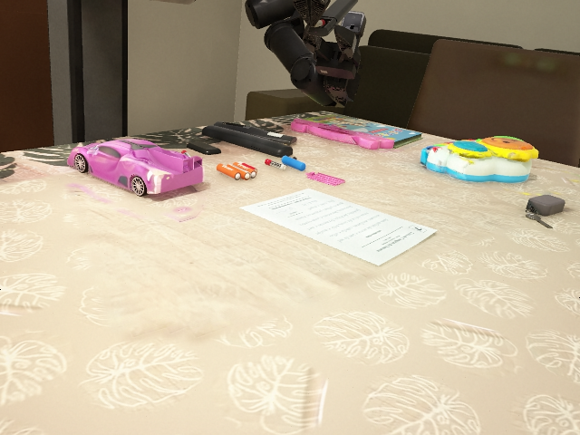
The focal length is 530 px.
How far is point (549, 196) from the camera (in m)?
0.852
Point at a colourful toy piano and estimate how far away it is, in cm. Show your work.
Pixel: (484, 156)
Endpoints: (420, 159), (530, 159)
Apparent span = 530 - 420 = 110 px
Physical span ≈ 20.0 cm
Distance from the camera = focal length × physical span / apparent span = 530 × 20.0 / 110 = 96.4 cm
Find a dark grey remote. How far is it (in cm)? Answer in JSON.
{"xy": [240, 136], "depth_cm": 101.9}
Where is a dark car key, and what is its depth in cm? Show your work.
Pixel: (538, 207)
Endpoints: (528, 200), (555, 213)
Apparent span = √((555 - 528)² + (213 - 200)²) = 30 px
Physical span ≈ 4.6 cm
Distance from the camera = focal length × physical span / apparent span = 530 × 4.6 / 30 = 81.3 cm
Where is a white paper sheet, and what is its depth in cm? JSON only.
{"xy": [352, 229], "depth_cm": 67.3}
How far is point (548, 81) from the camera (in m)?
1.407
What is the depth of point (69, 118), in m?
1.185
